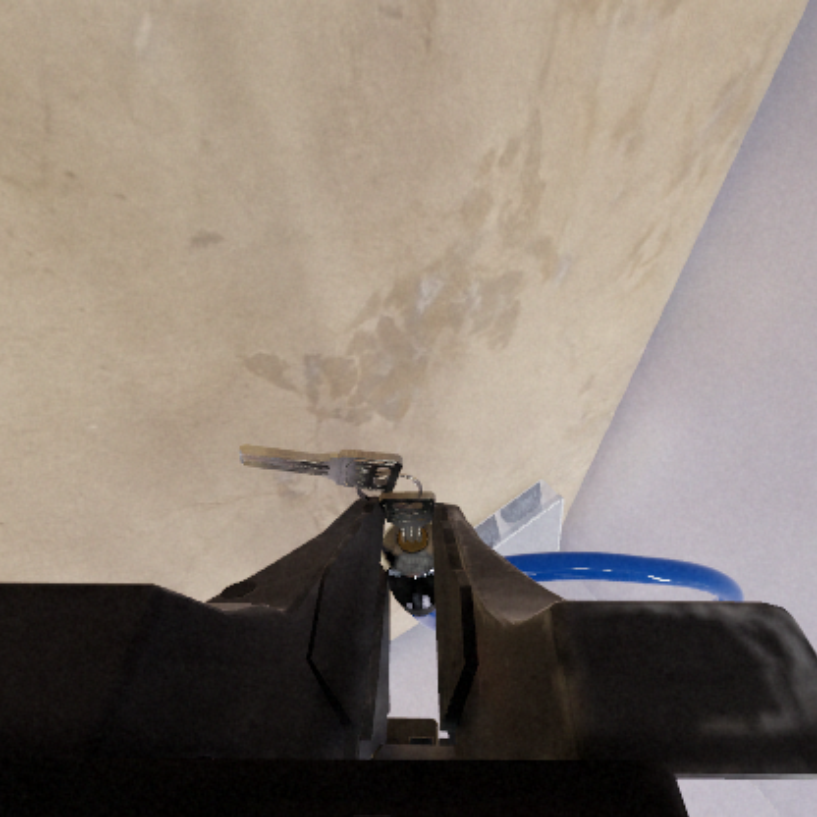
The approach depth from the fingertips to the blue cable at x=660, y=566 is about 0.5 cm.
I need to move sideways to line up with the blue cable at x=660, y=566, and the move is 10.7 cm right.
